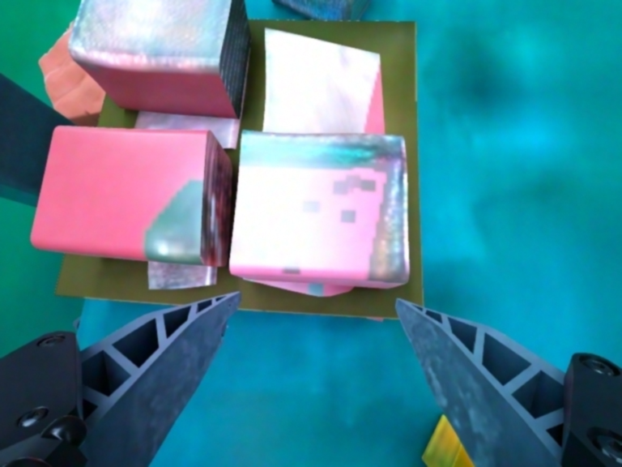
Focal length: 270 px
the surface at x=183, y=161 less than 10 inches from the end effector fingertips
True or false?
True.

Is the surface at x=193, y=172 beyond where the jaws end up after a 2 inches advance along their pointing direction? True or false?
True.

The surface at x=193, y=172, left or right of the fingertips, and how much (inches)? A rough figure will do. Answer in a sentence.
That's 4 inches left.

Which direction and how far sideways to align the fingertips with the surface at x=258, y=173 (inches)? A rough figure will do. Answer in a sentence.
I'd say 2 inches left.

find the forward offset of the surface at x=258, y=173 from the fingertips along the gripper's pointing direction
Report lengths in inches. A rough figure will do. Tell me briefly.
About 4 inches along the axis.

In the wrist image, what vertical offset does the surface at x=258, y=173 have from the end effector's pointing axis (inches)? A rough figure will do. Tell me briefly.
2 inches up.

